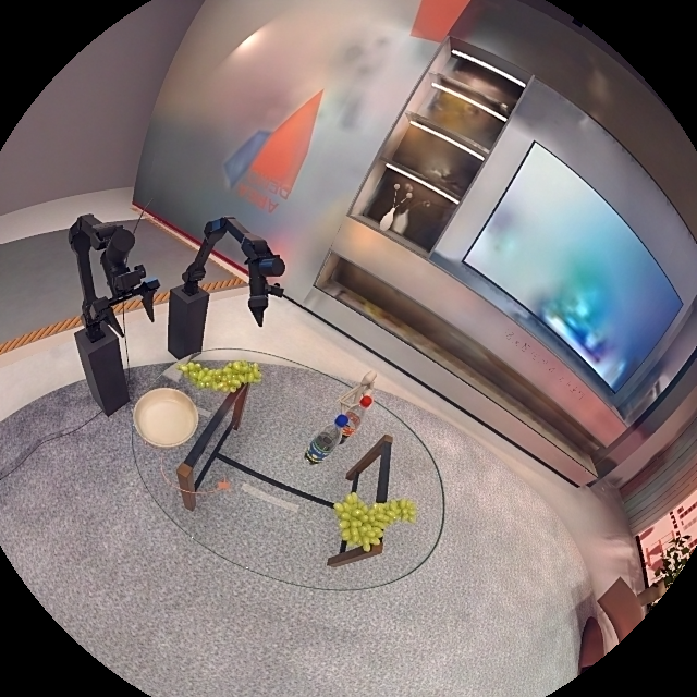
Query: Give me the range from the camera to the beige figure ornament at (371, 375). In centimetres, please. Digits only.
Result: 88.0
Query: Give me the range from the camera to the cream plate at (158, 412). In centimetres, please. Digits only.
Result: 64.6
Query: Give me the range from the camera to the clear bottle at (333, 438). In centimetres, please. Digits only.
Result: 67.1
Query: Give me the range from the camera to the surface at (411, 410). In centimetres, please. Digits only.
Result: 178.5
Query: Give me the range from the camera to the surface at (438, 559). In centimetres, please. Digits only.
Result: 100.1
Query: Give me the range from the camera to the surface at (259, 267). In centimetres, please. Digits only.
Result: 78.3
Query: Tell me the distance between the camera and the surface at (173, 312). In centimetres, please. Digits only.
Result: 110.8
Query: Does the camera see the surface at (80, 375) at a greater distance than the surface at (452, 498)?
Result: No
